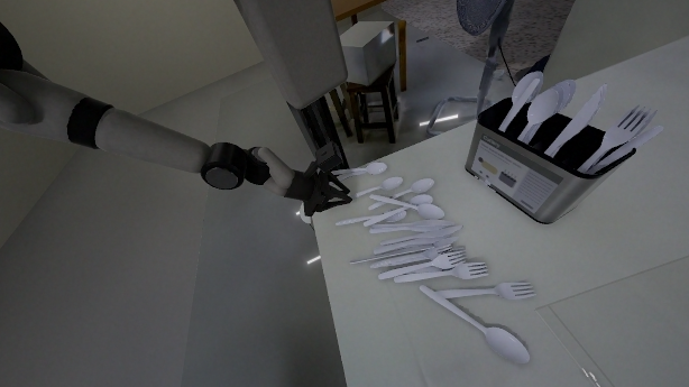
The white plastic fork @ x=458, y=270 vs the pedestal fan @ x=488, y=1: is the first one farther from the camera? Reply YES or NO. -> NO
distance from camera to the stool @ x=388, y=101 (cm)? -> 136.5 centimetres
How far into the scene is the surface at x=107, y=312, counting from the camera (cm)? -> 139.5 centimetres
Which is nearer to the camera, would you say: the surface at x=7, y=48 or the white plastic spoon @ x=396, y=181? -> The surface at x=7, y=48
